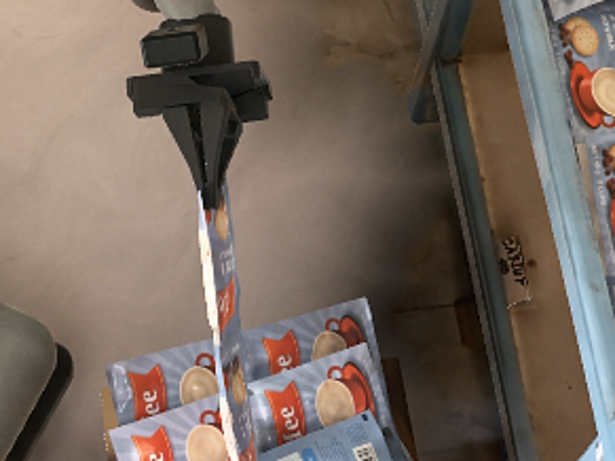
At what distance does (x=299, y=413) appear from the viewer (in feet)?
5.840

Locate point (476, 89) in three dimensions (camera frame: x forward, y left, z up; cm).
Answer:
(214.2, -18.3, 15.2)

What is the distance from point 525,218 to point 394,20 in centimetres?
37.8

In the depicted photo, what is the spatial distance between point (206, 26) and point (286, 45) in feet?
2.707

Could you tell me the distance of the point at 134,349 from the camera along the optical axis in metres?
2.177

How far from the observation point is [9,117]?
2268 mm

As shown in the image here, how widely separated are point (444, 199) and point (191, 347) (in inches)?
23.09

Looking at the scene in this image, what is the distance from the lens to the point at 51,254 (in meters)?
2.210

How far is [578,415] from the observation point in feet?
6.606

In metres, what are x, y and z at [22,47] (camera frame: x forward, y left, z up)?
(2.301, 0.328, 0.210)

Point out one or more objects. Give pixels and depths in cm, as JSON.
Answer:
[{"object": "coffee sachet strip", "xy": [212, 252], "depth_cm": 151.0}]

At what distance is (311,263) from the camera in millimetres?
2231

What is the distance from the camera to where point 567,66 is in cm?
176.9

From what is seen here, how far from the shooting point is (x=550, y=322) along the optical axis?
204.9 centimetres
